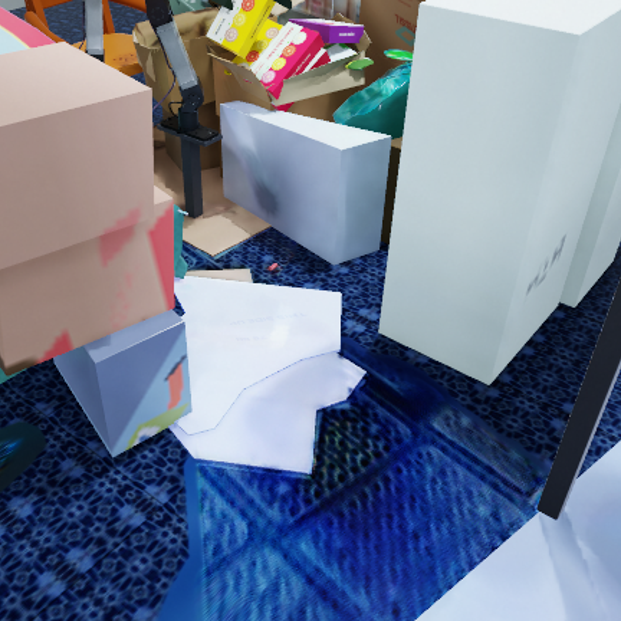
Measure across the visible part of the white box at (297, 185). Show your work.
Physical size ≈ 38.3 cm
Opposite edges: (286, 235), (313, 118)
Size in pixels = sqrt((313 - 286)^2 + (235 - 118)^2) = 120 px
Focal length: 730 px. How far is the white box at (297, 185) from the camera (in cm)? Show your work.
Distance from the camera = focal length * physical size / size in pixels = 730 * 38.3 / 120 = 233.0 cm
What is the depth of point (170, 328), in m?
1.543
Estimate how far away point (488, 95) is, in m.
1.450
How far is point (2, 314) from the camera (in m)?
1.378
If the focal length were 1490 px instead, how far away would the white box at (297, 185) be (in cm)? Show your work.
Distance from the camera = focal length * physical size / size in pixels = 1490 * 38.3 / 120 = 475.6 cm
